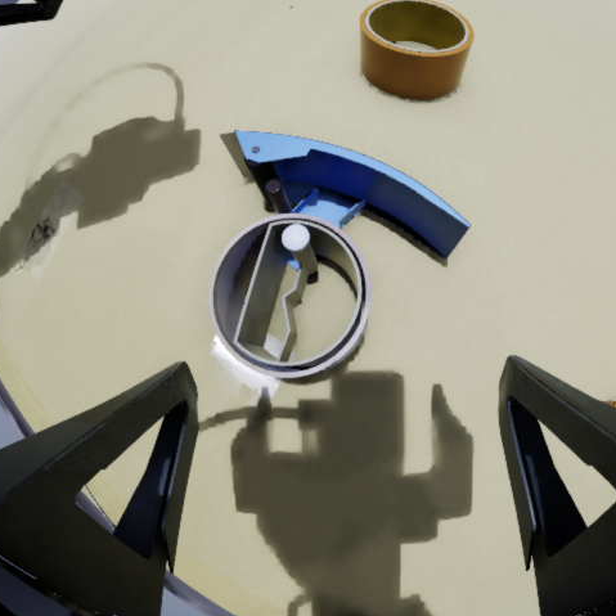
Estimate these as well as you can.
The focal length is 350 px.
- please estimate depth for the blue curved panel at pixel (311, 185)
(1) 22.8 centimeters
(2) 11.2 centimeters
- (1)
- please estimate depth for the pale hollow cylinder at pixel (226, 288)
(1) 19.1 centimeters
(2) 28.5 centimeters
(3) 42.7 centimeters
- (1)
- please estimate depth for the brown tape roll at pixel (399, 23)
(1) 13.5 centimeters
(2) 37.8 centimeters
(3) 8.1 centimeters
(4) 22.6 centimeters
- (4)
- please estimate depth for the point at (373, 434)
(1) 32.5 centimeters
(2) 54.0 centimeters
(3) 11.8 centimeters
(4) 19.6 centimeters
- (4)
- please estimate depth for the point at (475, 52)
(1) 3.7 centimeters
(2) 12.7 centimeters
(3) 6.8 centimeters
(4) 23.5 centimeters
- (4)
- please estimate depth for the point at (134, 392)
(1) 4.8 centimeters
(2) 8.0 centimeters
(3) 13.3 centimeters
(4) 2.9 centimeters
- (2)
